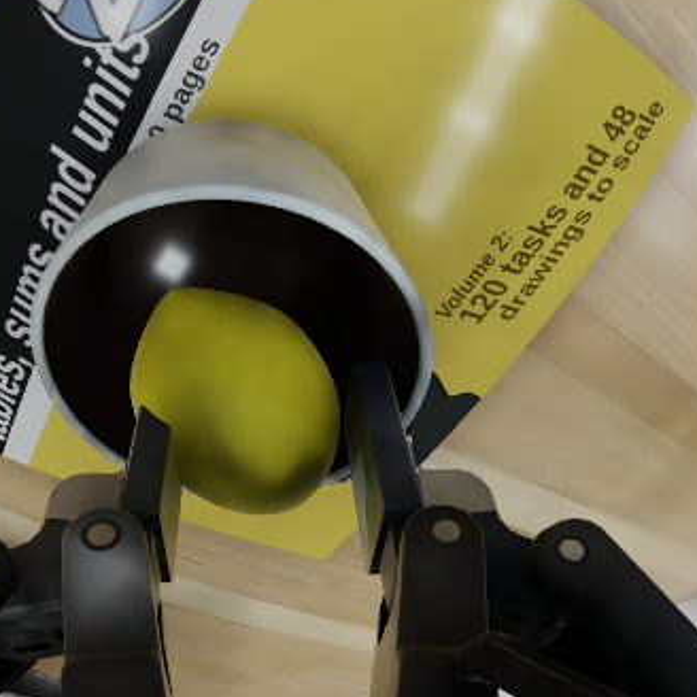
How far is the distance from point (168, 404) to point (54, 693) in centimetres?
19.1

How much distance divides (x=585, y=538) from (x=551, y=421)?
172 mm

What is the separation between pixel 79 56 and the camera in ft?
0.44

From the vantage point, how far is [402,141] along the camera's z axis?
16.0 cm

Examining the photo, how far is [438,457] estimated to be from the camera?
10.03 inches

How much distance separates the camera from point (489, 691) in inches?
2.61

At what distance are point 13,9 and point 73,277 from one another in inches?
2.73

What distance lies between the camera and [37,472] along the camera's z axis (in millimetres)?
231

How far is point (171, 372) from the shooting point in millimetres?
103

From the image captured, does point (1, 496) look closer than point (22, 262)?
No

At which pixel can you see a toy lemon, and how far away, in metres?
(228,389), 0.102 metres

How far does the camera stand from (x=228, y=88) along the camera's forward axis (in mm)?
145

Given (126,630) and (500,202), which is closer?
(126,630)

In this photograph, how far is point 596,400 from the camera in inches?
9.91

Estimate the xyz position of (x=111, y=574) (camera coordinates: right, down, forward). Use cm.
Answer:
(-3.0, 3.1, 7.8)

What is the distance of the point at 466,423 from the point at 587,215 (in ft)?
0.32

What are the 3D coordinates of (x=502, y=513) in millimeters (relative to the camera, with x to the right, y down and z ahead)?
(73, 78, 287)
